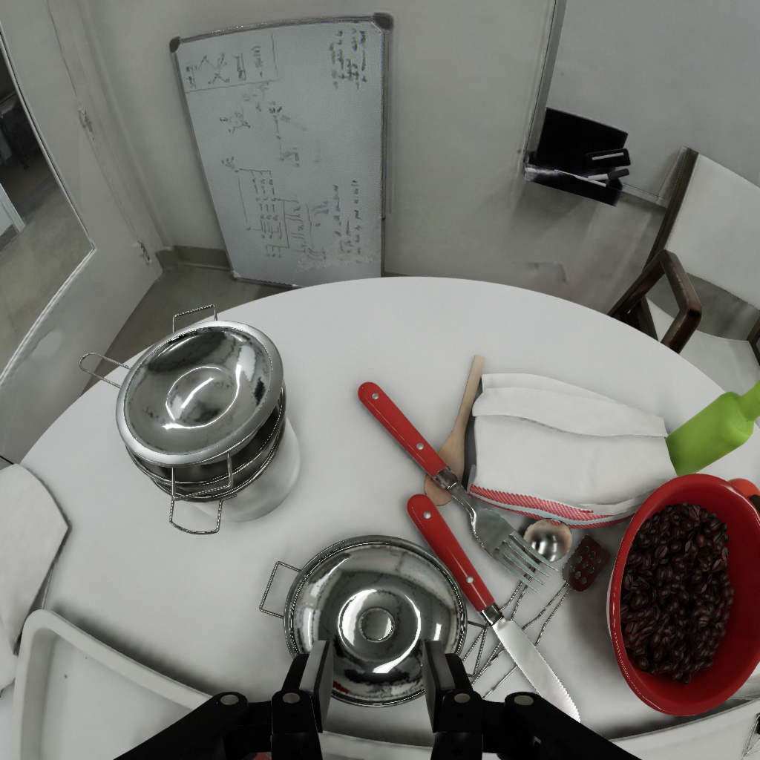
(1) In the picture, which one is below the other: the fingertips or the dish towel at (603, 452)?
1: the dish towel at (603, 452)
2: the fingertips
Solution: 2
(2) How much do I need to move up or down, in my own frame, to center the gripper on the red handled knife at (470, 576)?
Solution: 2mm up.
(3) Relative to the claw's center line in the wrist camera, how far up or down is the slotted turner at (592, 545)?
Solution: 10mm up.
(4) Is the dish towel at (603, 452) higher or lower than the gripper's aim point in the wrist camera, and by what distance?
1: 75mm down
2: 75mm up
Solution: 2
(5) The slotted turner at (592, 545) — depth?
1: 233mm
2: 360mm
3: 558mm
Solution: 1
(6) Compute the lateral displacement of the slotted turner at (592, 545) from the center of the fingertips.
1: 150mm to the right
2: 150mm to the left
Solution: 1
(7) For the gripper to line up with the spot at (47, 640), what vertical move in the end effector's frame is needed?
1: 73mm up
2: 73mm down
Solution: 2
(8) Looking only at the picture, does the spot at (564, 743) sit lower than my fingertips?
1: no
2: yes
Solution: 2
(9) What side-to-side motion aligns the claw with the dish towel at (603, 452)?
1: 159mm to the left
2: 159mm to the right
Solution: 2
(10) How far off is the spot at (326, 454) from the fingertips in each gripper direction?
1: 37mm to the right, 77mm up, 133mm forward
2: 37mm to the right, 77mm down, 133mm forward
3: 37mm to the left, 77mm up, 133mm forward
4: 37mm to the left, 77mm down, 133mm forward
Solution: 3
